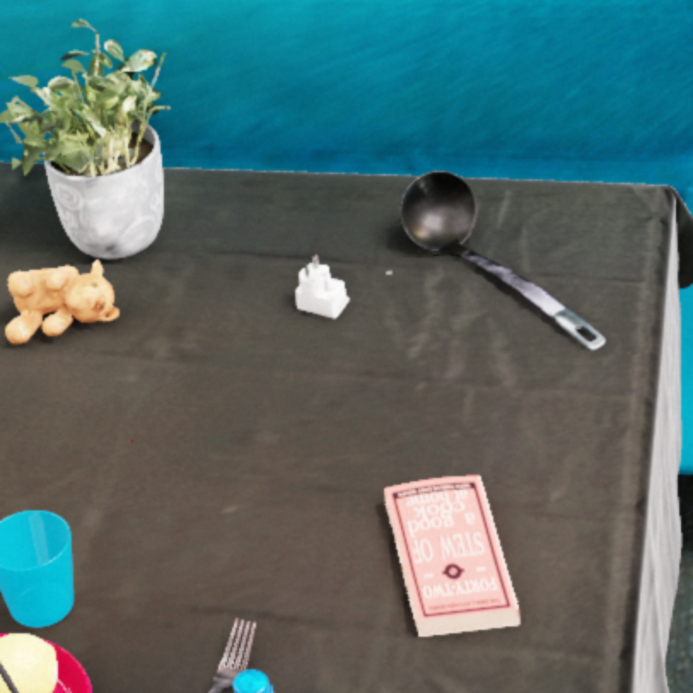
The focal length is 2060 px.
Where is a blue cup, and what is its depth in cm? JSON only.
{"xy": [12, 547], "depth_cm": 186.2}
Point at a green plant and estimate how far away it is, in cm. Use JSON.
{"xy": [125, 154], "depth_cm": 221.7}
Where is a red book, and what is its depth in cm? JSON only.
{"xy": [475, 576], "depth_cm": 181.9}
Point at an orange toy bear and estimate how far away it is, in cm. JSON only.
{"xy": [91, 289], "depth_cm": 218.7}
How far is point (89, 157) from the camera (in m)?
2.192
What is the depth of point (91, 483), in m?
2.003
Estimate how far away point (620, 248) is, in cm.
222.4
